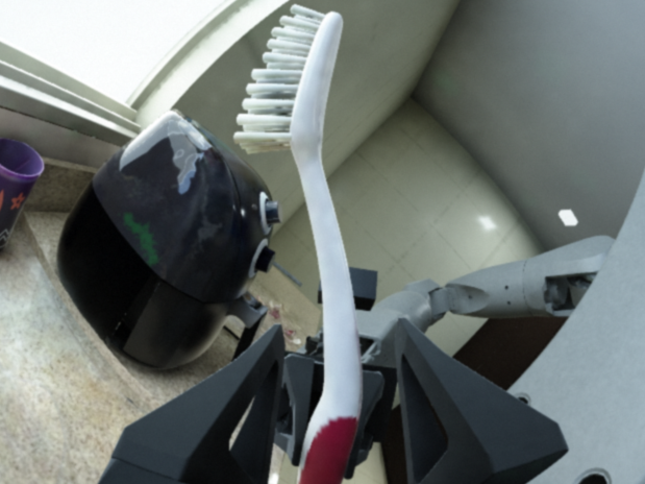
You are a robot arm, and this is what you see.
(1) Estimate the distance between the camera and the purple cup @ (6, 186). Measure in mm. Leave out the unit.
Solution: 175
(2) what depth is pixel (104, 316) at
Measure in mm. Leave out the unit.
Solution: 261
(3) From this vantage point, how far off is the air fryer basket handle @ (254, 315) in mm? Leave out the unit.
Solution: 374
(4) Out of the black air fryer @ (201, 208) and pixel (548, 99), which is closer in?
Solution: black air fryer @ (201, 208)
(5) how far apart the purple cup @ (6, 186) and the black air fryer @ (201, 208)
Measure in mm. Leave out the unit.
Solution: 256
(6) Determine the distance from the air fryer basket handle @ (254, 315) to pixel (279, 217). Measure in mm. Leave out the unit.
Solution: 138
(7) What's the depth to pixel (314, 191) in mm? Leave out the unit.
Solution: 102
